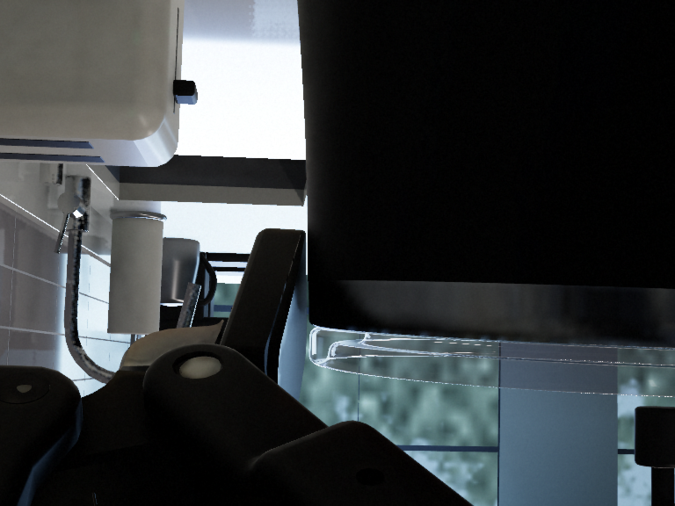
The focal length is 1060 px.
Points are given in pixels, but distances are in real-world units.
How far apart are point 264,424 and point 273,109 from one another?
4.599 feet

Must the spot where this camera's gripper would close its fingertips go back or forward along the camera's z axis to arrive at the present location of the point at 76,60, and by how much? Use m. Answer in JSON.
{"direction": "forward", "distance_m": 0.624}

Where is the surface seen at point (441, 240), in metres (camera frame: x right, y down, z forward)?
(0.012, -0.001, 0.117)

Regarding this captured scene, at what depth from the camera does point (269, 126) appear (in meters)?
1.594

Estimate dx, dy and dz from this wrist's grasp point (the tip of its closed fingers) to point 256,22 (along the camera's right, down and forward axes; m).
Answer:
(-0.121, -0.243, 0.936)

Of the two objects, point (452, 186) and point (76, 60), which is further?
point (76, 60)

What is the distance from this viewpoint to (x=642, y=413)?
64.3cm

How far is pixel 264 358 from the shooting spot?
122mm

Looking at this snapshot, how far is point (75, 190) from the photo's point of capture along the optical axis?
2.069m

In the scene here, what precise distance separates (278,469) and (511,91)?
0.157ft

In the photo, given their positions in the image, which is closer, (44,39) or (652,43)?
(652,43)

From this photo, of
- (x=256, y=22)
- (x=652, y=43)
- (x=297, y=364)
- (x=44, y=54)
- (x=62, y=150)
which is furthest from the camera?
(x=256, y=22)

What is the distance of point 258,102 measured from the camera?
1.449m

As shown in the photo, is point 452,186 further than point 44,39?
No

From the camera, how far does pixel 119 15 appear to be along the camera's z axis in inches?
31.45

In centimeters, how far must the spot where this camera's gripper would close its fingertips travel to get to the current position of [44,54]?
69.0

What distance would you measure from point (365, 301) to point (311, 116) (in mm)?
28

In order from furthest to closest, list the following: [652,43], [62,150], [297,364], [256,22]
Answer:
[256,22], [62,150], [297,364], [652,43]

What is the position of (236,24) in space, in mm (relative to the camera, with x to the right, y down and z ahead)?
(-106, -241, 1113)

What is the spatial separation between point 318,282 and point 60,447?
4.3cm

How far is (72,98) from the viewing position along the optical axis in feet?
2.592

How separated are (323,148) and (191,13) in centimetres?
98.7

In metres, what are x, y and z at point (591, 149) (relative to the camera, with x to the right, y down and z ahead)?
(0.026, -0.011, 0.110)

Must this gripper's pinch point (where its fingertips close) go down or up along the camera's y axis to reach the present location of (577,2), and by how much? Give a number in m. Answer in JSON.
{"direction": "up", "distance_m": 0.028}

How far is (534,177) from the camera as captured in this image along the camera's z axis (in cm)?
11.2

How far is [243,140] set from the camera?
1.708m
